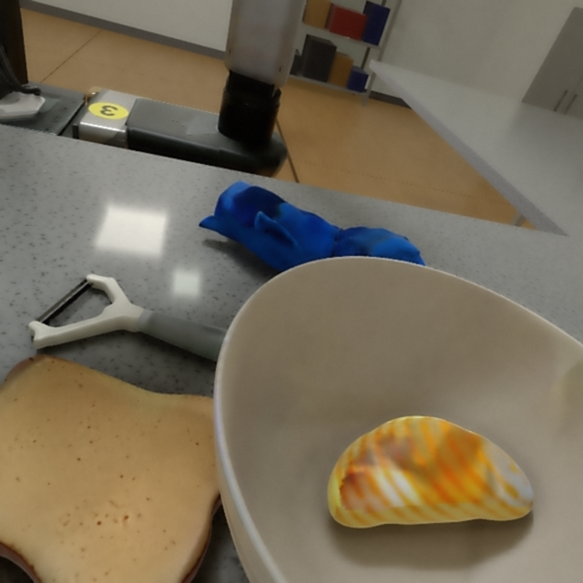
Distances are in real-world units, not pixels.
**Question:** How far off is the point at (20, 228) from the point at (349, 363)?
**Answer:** Approx. 261mm

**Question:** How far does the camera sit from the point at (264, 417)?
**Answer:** Approx. 210mm

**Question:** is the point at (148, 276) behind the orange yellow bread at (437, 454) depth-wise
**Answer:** Yes

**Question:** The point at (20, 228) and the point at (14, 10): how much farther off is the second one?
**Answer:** Approx. 232mm

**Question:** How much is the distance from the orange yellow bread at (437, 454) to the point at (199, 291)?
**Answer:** Approx. 195mm

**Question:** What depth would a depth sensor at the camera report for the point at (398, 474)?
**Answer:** Approx. 192mm

